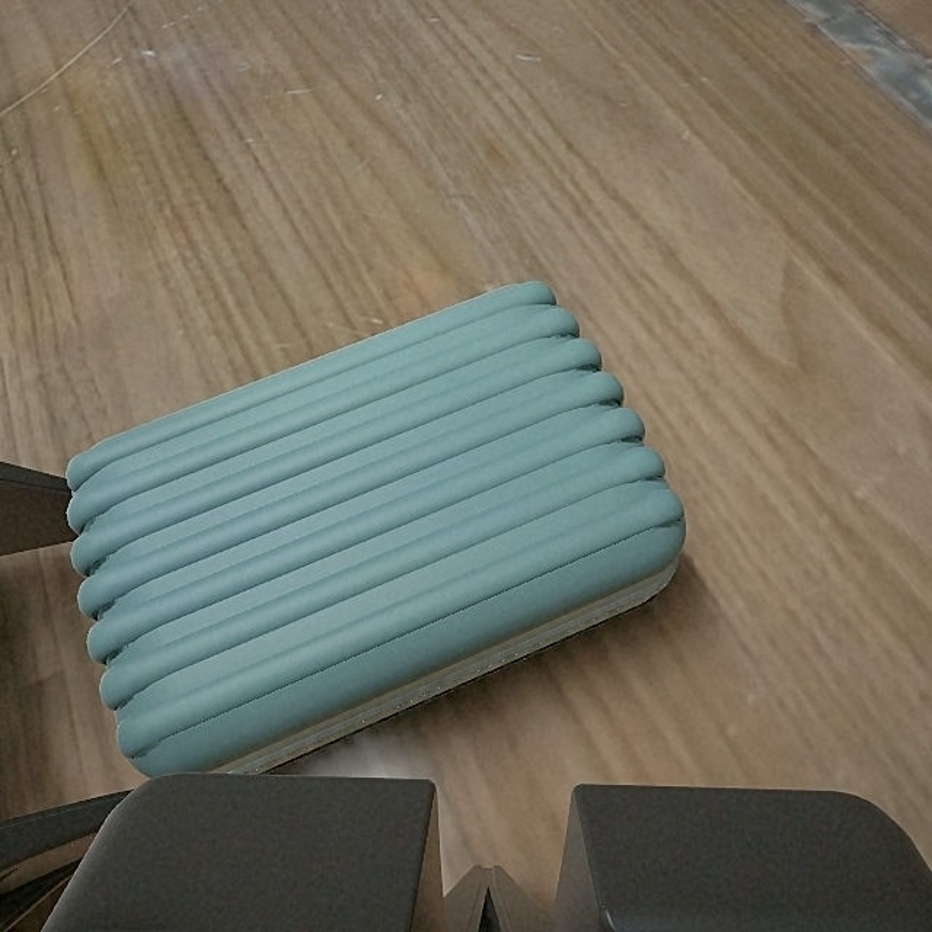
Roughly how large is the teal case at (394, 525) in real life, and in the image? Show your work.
Real size ≈ 11.3 cm
Opposite edges: (87, 644), (644, 430)
Size in pixels = sqrt((644 - 87)^2 + (644 - 430)^2) = 597 px
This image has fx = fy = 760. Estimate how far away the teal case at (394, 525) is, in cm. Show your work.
Depth = focal length * real size / size in pixels = 760 * 11.3 / 597 = 14.4 cm
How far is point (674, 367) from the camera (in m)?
0.210
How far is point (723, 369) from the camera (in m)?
0.208
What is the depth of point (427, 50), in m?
0.278
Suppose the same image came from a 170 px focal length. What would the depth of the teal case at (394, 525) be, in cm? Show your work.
Depth = focal length * real size / size in pixels = 170 * 11.3 / 597 = 3.2 cm
